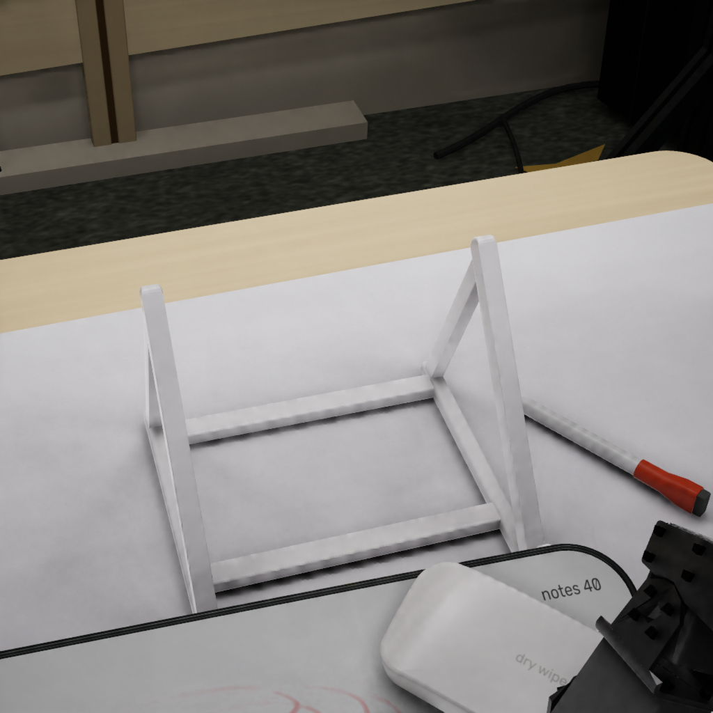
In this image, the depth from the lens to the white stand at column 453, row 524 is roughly 638 mm.
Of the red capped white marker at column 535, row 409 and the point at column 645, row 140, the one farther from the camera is the point at column 645, row 140.
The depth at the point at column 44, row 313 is 800 mm.
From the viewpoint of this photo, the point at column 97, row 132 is 2066 mm away.
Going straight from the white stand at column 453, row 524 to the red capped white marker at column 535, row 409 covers 104 mm.
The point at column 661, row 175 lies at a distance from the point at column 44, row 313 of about 490 mm.
